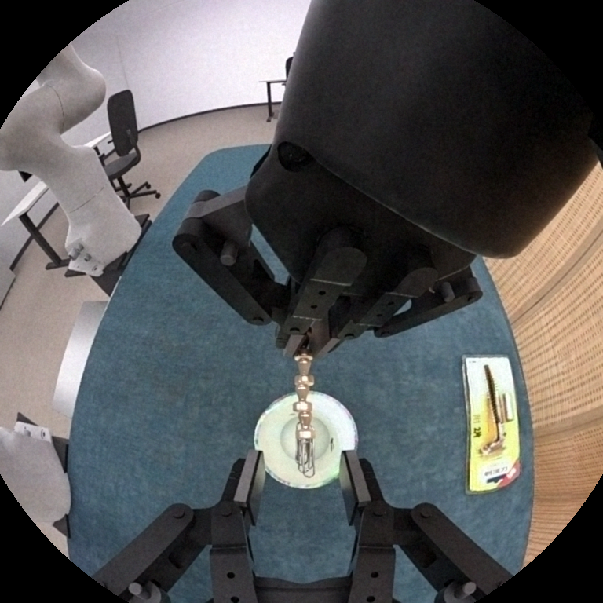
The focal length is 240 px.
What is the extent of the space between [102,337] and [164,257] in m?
0.180

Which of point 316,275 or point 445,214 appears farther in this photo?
point 316,275

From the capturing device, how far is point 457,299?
91 millimetres

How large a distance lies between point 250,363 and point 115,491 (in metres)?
0.271

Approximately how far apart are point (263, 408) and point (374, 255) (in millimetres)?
233

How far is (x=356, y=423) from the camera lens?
0.785 feet

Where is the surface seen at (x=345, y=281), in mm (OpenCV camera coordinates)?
(13, -6, 69)

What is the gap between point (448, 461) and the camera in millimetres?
203

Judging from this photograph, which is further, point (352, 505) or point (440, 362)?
point (440, 362)

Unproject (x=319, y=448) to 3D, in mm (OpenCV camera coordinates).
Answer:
(19, 155, 220)

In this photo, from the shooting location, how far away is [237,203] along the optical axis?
0.063 m

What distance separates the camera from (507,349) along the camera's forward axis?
27.6cm

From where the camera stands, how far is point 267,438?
18.1 cm

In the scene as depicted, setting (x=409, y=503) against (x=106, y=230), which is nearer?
(x=409, y=503)

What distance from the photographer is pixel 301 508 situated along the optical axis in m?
0.187

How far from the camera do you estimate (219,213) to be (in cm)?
6.5

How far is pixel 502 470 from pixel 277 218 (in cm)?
38.2
